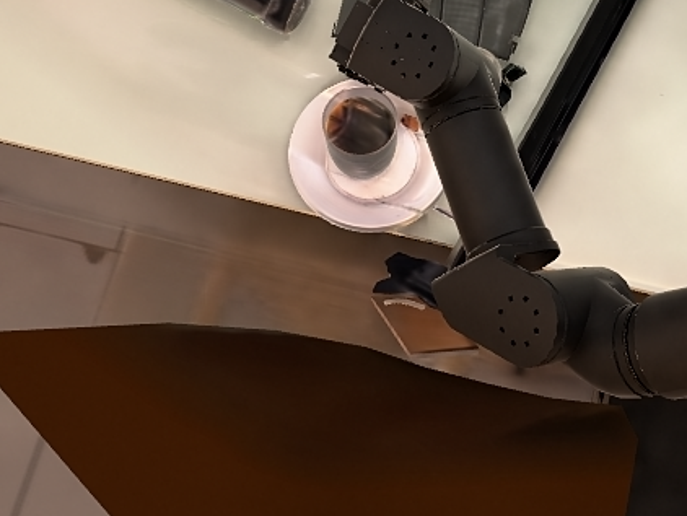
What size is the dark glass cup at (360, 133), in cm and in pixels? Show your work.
Actual size ≈ 10.6 cm
Edges: (360, 86), (360, 178)
Size in pixels = 178 - 86 = 92 px
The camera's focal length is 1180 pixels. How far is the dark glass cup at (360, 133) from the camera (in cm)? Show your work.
Distance from the camera = focal length × actual size / size in pixels = 1180 × 10.6 / 92 = 136.0 cm
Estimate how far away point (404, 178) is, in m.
1.37
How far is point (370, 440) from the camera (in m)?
1.54
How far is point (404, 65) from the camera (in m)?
1.04
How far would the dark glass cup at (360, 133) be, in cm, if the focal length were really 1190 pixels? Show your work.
Distance from the camera = focal length × actual size / size in pixels = 1190 × 10.6 / 92 = 137.1 cm
